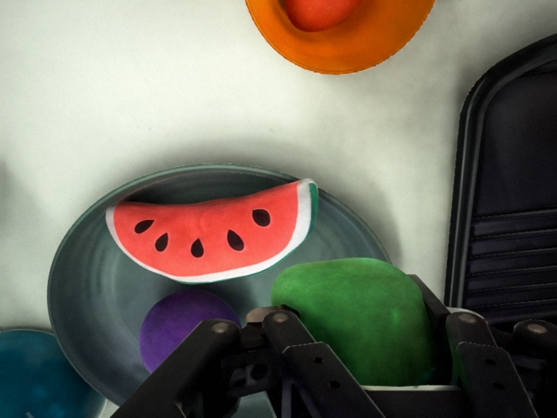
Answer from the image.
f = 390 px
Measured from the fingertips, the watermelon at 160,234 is 0.12 metres away.
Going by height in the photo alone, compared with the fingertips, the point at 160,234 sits higher.
